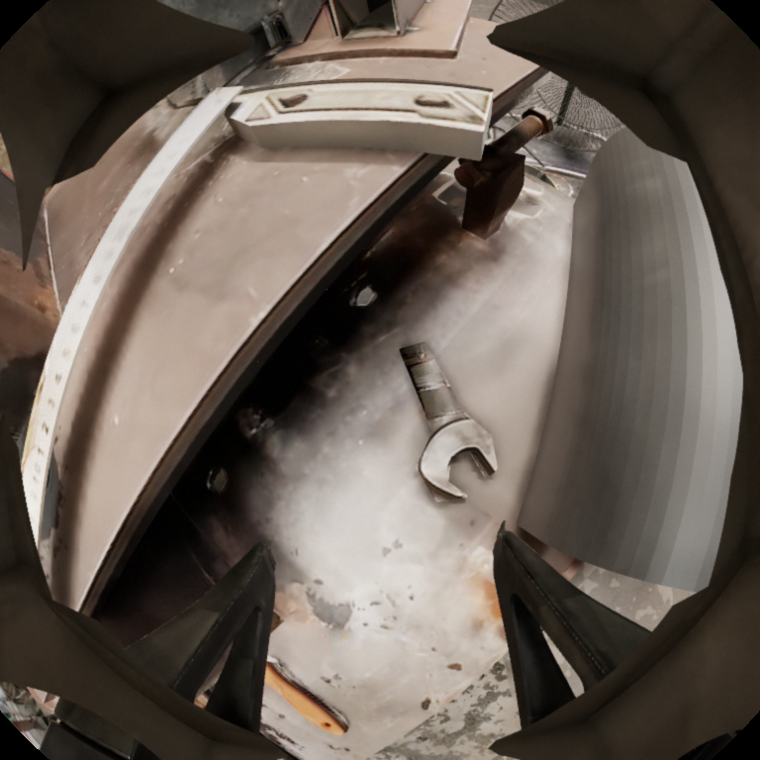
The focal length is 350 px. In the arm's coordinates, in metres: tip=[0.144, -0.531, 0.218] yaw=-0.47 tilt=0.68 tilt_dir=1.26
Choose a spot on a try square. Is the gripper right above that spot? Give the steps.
Try square: at (438, 125)
Going straight down, the gripper lands at: (412, 501)
Offset right in the image ≈ 0.029 m
Offset up in the image ≈ 0.138 m
Image right, in the arm's axes = (cos(yaw), sin(yaw)) = (cos(-0.47), sin(-0.47)) = (0.892, -0.453)
Image up, in the arm's axes = (-sin(yaw), cos(yaw)) = (0.453, 0.892)
Move = offset right * image right + offset up * image up = 0.029 * (0.892, -0.453) + 0.138 * (0.453, 0.892) = (0.088, 0.110) m
Target = tip + move = (0.144, -0.531) + (0.088, 0.110) = (0.232, -0.421) m
Distance to move = sqrt(0.088^2 + 0.110^2) = 0.141 m
Lined up (within 0.02 m)? 0.141 >= 0.02, so no
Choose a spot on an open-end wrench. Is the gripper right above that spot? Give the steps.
Open-end wrench: at (431, 387)
Going straight down, the gripper lands at: (412, 501)
Offset right in the image ≈ 0.019 m
Offset up in the image ≈ 0.084 m
Image right, in the arm's axes = (cos(yaw), sin(yaw)) = (cos(-0.47), sin(-0.47)) = (0.892, -0.453)
Image up, in the arm's axes = (-sin(yaw), cos(yaw)) = (0.453, 0.892)
Move = offset right * image right + offset up * image up = 0.019 * (0.892, -0.453) + 0.084 * (0.453, 0.892) = (0.055, 0.066) m
Target = tip + move = (0.144, -0.531) + (0.055, 0.066) = (0.199, -0.465) m
Distance to move = sqrt(0.055^2 + 0.066^2) = 0.086 m
Lined up (within 0.02 m)? 0.086 >= 0.02, so no
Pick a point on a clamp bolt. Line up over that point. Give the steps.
Clamp bolt: at (539, 125)
Going straight down, the gripper lands at: (412, 501)
Offset right in the image ≈ 0.139 m
Offset up in the image ≈ 0.292 m
Image right, in the arm's axes = (cos(yaw), sin(yaw)) = (cos(-0.47), sin(-0.47)) = (0.892, -0.453)
Image up, in the arm's axes = (-sin(yaw), cos(yaw)) = (0.453, 0.892)
Move = offset right * image right + offset up * image up = 0.139 * (0.892, -0.453) + 0.292 * (0.453, 0.892) = (0.256, 0.197) m
Target = tip + move = (0.144, -0.531) + (0.256, 0.197) = (0.400, -0.334) m
Distance to move = sqrt(0.256^2 + 0.197^2) = 0.323 m
Lined up before the move (within 0.02 m)? 0.323 >= 0.02, so no
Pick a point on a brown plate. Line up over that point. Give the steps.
Brown plate: at (432, 40)
Going straight down, the gripper lands at: (412, 501)
Offset right in the image ≈ 0.043 m
Offset up in the image ≈ 0.258 m
Image right, in the arm's axes = (cos(yaw), sin(yaw)) = (cos(-0.47), sin(-0.47)) = (0.892, -0.453)
Image up, in the arm's axes = (-sin(yaw), cos(yaw)) = (0.453, 0.892)
Move = offset right * image right + offset up * image up = 0.043 * (0.892, -0.453) + 0.258 * (0.453, 0.892) = (0.155, 0.211) m
Target = tip + move = (0.144, -0.531) + (0.155, 0.211) = (0.299, -0.320) m
Distance to move = sqrt(0.155^2 + 0.211^2) = 0.262 m
Lined up before the move (within 0.02 m)? 0.262 >= 0.02, so no
